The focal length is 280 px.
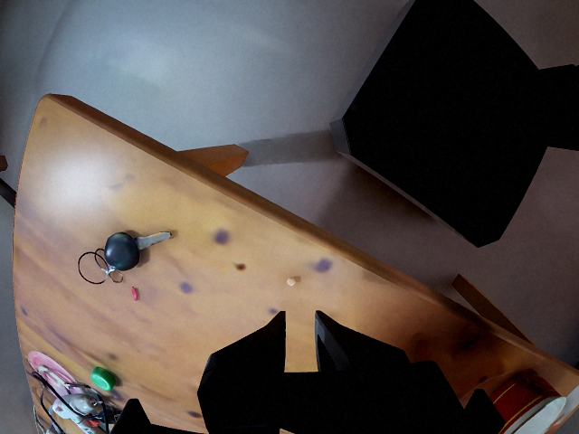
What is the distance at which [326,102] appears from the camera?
836mm

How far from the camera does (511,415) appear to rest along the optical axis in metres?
0.204

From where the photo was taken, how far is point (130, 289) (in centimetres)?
20.6

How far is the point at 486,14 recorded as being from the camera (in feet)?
1.678

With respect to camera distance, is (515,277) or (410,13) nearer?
(410,13)

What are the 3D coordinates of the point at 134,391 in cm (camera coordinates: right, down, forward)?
(-17.7, 19.8, 24.5)

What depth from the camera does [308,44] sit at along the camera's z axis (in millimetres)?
782

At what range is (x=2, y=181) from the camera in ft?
2.858

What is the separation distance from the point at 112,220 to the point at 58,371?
0.268 metres

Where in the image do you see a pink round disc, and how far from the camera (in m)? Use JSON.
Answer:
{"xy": [33, 361], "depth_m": 0.244}

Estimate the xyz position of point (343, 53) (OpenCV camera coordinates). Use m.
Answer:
(0.172, -0.523, 0.790)

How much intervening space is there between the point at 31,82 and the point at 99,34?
1.399 feet

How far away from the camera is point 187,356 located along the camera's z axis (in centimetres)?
22.5

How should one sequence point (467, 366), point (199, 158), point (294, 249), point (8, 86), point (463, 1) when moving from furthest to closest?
point (8, 86)
point (463, 1)
point (199, 158)
point (467, 366)
point (294, 249)

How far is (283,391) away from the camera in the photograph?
2.54 inches

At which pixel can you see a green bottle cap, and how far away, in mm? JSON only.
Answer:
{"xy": [97, 377], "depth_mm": 226}

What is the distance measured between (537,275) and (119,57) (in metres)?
2.085

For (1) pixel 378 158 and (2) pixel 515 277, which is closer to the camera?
(1) pixel 378 158

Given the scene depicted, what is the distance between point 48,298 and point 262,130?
29.90 inches
